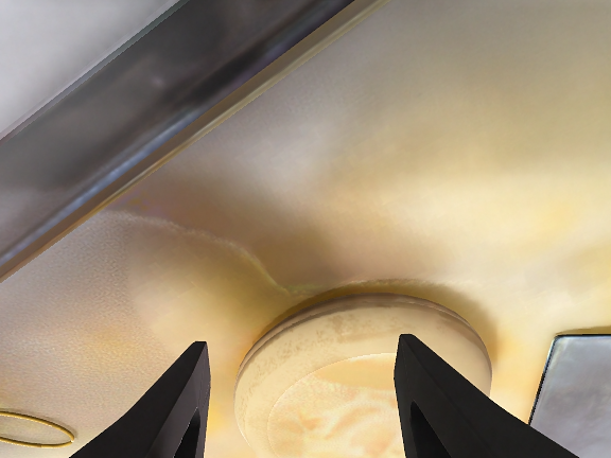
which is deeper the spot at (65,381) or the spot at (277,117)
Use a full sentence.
Of the spot at (65,381) and the spot at (277,117), the one farther from the camera is the spot at (65,381).

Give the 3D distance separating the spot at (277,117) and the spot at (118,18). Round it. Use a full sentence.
Measured in 3D, the distance from the spot at (277,117) to the spot at (118,18) is 83 centimeters.

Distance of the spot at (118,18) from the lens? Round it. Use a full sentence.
The spot at (118,18) lies at roughly 83 centimeters from the camera.

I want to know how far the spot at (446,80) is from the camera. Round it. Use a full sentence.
The z-distance from the camera to the spot at (446,80) is 14 centimeters.

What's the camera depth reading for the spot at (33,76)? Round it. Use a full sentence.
In camera coordinates, the spot at (33,76) has a depth of 86 centimeters.

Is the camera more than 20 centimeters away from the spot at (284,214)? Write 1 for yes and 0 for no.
0

